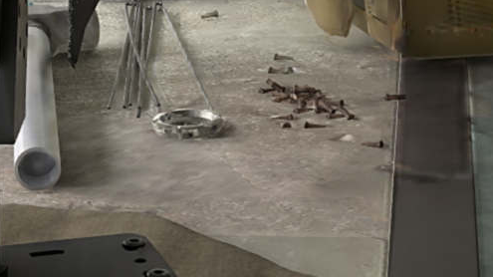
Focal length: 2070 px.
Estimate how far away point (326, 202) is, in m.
1.01
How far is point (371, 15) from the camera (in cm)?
130.0
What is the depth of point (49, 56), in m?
1.25
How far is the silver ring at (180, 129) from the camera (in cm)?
113.7
